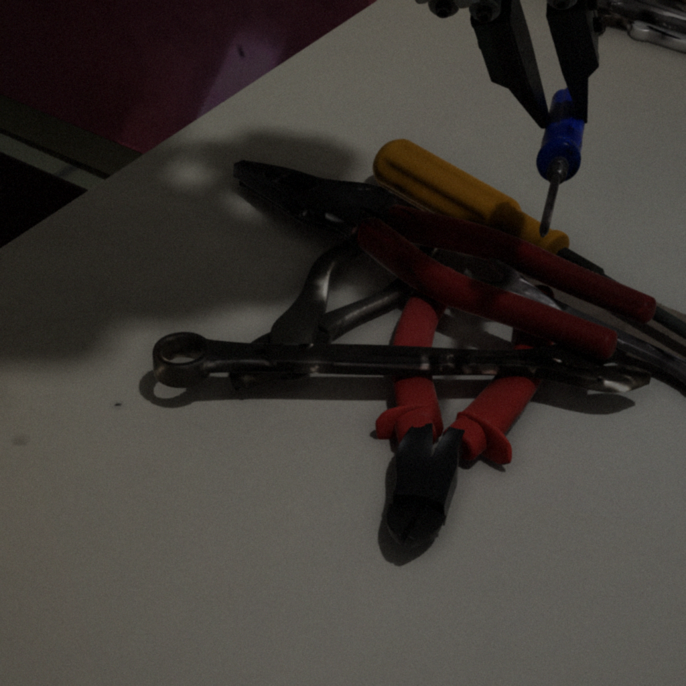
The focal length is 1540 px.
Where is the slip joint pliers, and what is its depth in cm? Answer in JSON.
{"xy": [313, 302], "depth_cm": 58.9}
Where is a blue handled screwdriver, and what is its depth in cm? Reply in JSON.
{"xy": [554, 162], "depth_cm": 51.1}
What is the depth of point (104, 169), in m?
1.27
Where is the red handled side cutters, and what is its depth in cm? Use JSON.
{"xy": [418, 489], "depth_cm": 50.5}
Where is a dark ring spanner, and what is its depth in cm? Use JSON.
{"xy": [445, 359], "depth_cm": 55.1}
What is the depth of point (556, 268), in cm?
59.0
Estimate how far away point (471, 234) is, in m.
0.61
